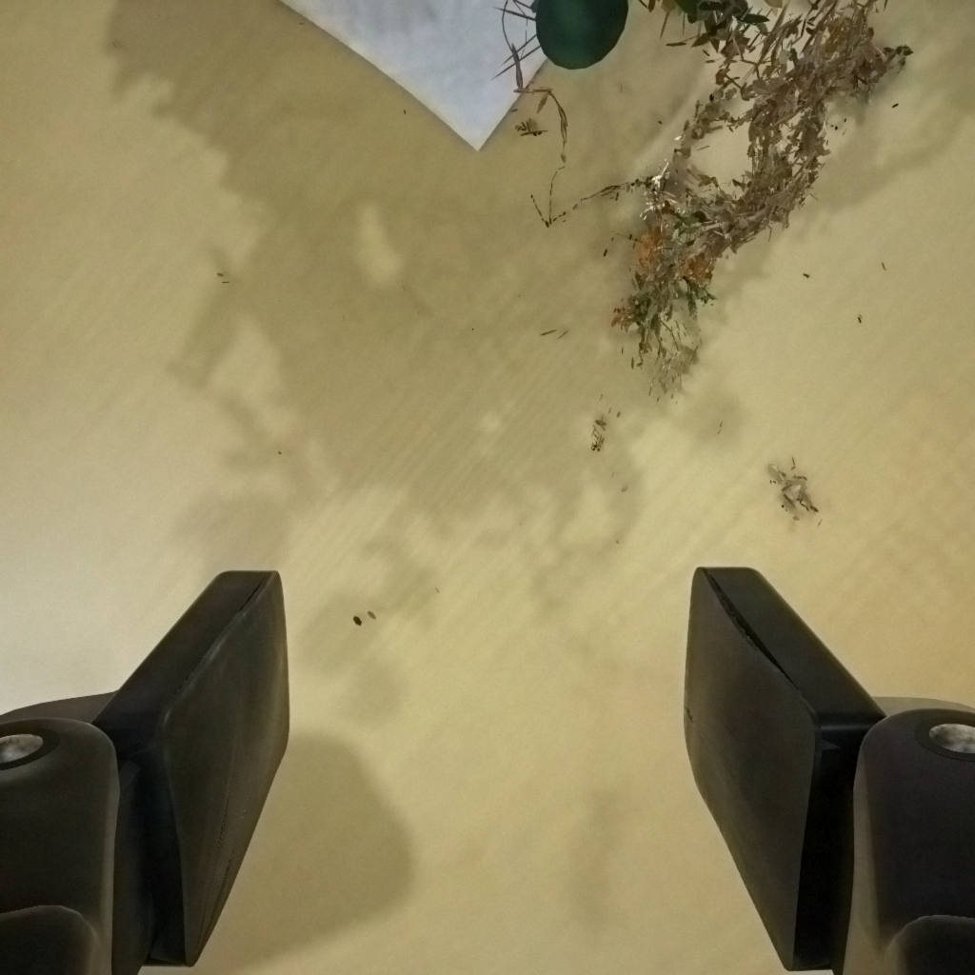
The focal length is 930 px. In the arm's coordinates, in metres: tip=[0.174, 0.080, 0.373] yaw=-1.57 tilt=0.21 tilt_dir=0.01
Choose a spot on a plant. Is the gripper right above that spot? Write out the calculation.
Plant: at (657, 297)
Where the gripper would land: (489, 506)
Error right in the image ≈ 0.060 m
Error up in the image ≈ 0.078 m
Image right, in the arm's axes = (cos(yaw), sin(yaw)) = (cos(-1.57), sin(-1.57)) = (0.001, -1.000)
Image up, in the arm's axes = (-sin(yaw), cos(yaw)) = (1.000, 0.001)
Move = error right × image right + error up × image up = 0.060 × (0.001, -1.000) + 0.078 × (1.000, 0.001) = (0.078, -0.060) m
New position = tip + move = (0.174, 0.080) + (0.078, -0.060) = (0.252, 0.020) m
Length of the move = √(0.078² + (-0.060)²) = 0.098 m
Lined up (within 0.02 m)? 0.098 ≥ 0.02, so no
